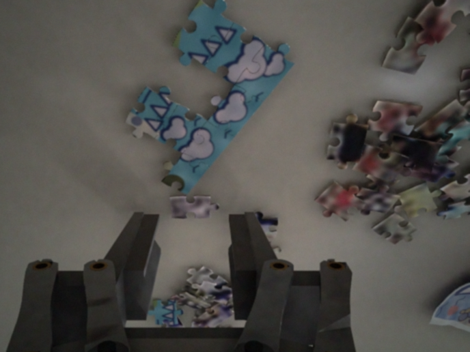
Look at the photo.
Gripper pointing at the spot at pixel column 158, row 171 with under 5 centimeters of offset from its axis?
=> yes
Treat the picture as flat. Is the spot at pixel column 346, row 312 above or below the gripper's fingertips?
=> below
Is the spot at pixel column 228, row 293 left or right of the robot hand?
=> right
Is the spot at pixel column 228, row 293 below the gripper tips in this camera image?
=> yes
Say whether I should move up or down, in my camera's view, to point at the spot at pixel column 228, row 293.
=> down
